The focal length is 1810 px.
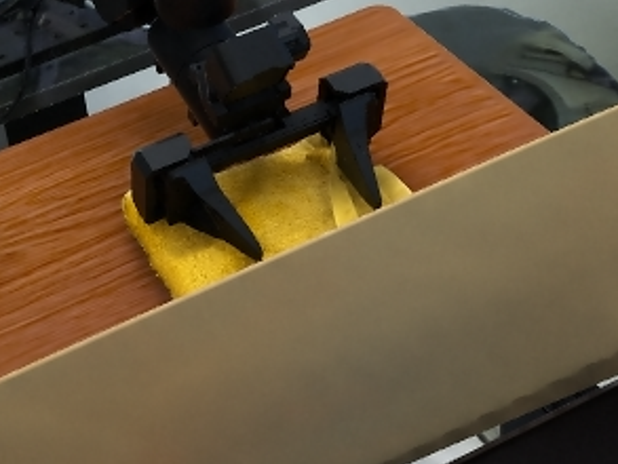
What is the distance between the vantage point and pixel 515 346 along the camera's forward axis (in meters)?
1.207

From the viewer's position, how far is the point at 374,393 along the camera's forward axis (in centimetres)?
115.2

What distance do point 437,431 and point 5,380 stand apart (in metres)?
0.390

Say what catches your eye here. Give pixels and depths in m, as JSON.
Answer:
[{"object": "brown cardboard sheet", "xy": [197, 372], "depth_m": 1.027}]

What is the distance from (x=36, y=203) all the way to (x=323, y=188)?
0.690 ft

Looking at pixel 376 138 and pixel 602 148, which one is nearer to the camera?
pixel 602 148

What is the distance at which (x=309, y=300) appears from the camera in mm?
1036

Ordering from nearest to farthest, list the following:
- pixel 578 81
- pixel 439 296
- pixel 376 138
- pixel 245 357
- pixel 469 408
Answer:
pixel 245 357
pixel 439 296
pixel 469 408
pixel 376 138
pixel 578 81

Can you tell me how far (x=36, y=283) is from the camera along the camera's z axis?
1.229 m

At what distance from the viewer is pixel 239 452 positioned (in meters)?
1.115

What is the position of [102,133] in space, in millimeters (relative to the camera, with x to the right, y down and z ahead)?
(-155, -74, 1356)

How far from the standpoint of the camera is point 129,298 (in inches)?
47.65

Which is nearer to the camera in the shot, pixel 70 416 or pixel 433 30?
pixel 70 416

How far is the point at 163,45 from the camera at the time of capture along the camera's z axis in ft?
4.172

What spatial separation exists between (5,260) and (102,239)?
0.068 m

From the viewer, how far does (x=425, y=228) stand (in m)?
1.048

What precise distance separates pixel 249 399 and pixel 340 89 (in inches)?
10.17

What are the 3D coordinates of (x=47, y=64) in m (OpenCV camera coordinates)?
(-0.219, -0.140, 1.509)
